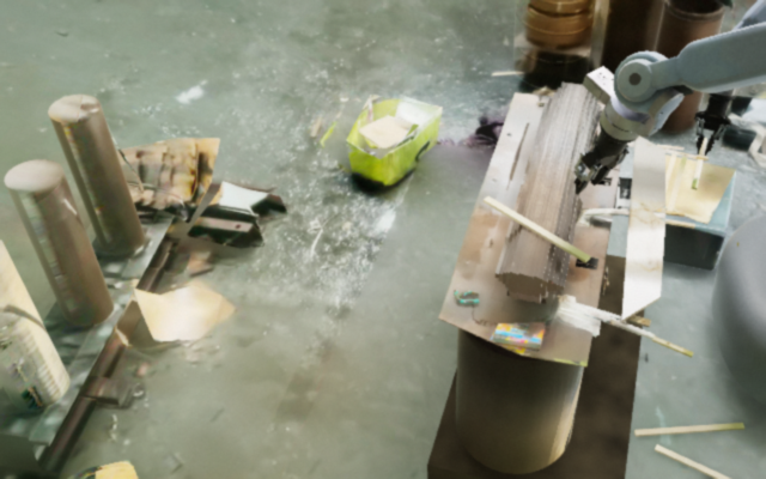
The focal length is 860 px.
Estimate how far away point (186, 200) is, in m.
2.443
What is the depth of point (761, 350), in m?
1.907
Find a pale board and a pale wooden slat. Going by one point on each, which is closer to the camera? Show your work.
Pale board: pixel (654, 162), depth ≈ 185.0 cm
Pale wooden slat: pixel (508, 210), depth ≈ 163.3 cm
Compare the depths: 163.3 < 185.0
Closer: pale wooden slat
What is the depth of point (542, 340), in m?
1.539
